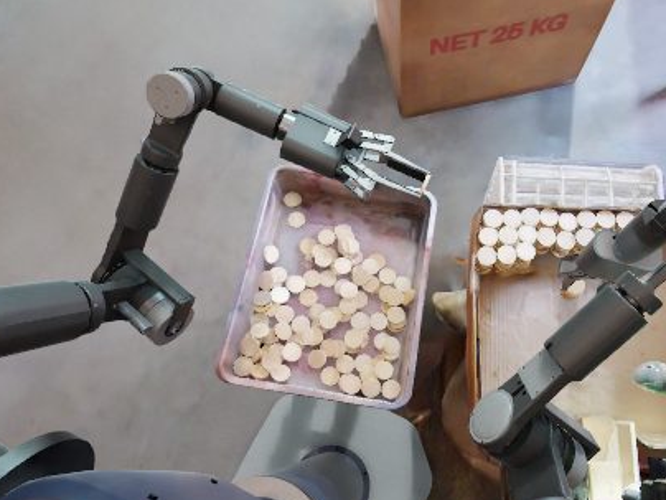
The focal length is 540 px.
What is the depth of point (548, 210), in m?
1.009
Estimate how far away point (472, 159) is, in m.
1.781
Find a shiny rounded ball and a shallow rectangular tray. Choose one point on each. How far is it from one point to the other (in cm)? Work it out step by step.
Shiny rounded ball: pixel (658, 383), depth ≈ 76.4 cm
Shallow rectangular tray: pixel (403, 241), depth ≈ 112.6 cm
Difference in the image plane ≈ 41.8 cm
Depth difference = 112.6 − 76.4 = 36.2 cm
Total distance = √(difference in the image plane² + depth difference²) = √(41.8² + 36.2²) = 55.3 cm
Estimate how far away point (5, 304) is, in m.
0.604
